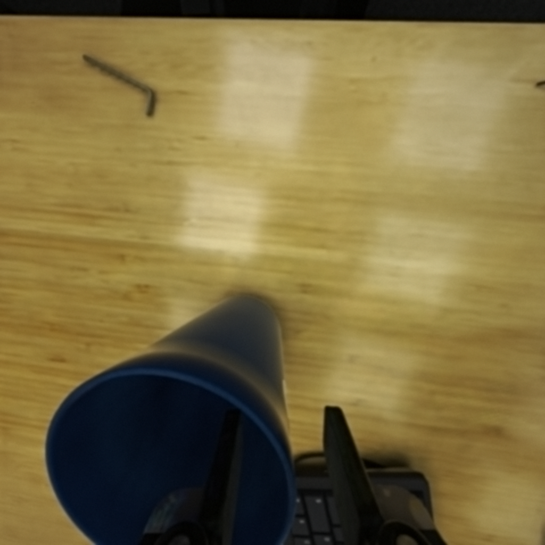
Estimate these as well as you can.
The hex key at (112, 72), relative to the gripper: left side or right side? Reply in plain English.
The hex key at (112, 72) lies to the gripper's left.
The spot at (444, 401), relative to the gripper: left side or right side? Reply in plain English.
The spot at (444, 401) lies to the gripper's right.
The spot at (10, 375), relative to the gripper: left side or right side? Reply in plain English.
The spot at (10, 375) lies to the gripper's left.
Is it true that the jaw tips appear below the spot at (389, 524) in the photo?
No.
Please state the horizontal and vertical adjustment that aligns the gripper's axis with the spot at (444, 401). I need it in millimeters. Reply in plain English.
To line the gripper up with the spot at (444, 401) in its own frame, it should move 136 mm right and 59 mm down.
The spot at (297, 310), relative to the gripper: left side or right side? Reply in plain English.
The spot at (297, 310) lies to the gripper's right.
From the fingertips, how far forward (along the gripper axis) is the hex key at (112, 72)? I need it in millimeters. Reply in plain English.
Measured along the approach axis, the fingertips are short of the hex key at (112, 72) by 104 mm.
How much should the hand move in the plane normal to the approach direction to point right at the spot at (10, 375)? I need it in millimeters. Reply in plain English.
The sideways and vertical offset from the gripper's axis to the spot at (10, 375) is 264 mm left and 64 mm down.
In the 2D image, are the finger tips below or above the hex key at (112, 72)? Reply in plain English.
The finger tips appear below the hex key at (112, 72) in the 2D image.
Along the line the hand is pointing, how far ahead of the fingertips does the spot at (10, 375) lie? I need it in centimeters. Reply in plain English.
The along-axis distance from the fingertips to the spot at (10, 375) works out to 12.2 cm.
